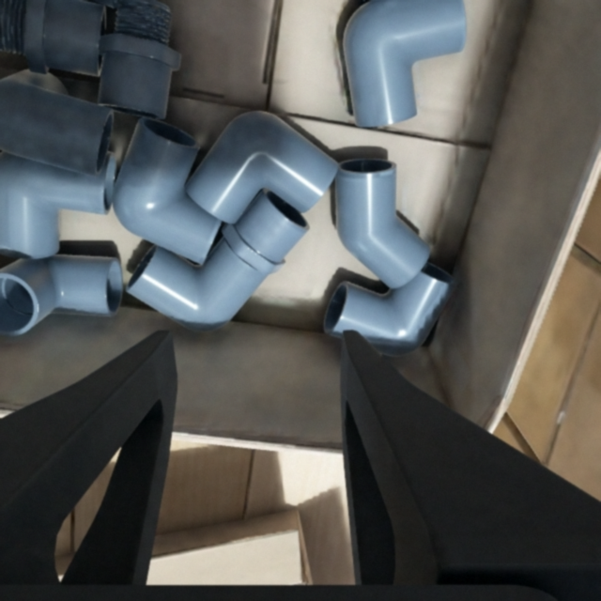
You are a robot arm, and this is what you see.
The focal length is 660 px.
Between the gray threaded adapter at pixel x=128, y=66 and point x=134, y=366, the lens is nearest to point x=134, y=366.
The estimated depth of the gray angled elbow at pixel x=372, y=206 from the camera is two hundred seventy-one millimetres.
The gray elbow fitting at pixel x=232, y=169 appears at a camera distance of two hundred sixty millimetres.
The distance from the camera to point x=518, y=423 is three hundred forty-nine millimetres.
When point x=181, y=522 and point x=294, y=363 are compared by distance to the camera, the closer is point x=294, y=363.
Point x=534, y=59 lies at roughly two hundred sixty millimetres from the camera.
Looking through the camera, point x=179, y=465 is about three hundred sixty-eight millimetres away.
